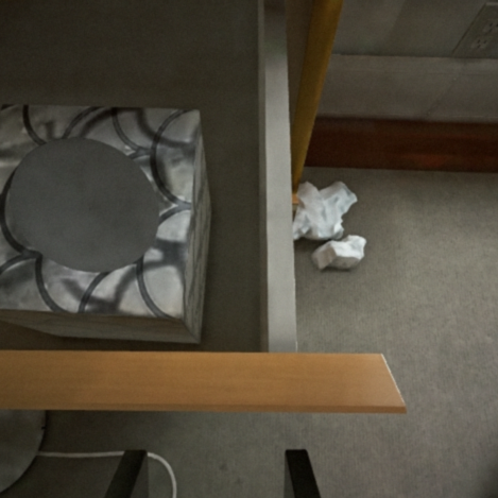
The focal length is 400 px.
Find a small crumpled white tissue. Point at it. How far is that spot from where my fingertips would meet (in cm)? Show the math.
Where the fingertips would meet: pixel (215, 470), depth ≈ 13.4 cm
Small crumpled white tissue: pixel (339, 256), depth ≈ 83.4 cm
Ahead = object depth − fingertip depth = 83.4 − 13.4 = 70.0 cm
Right of the fingertips ≈ 23.1 cm
Down from the fingertips ≈ -7.0 cm
Distance = √(ahead² + right² + down²) = √(70.0² + 23.1² + (-7.0)²) = 74.0 cm
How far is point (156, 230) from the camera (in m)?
0.194
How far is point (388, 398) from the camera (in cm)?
12.0
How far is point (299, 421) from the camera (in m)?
0.784
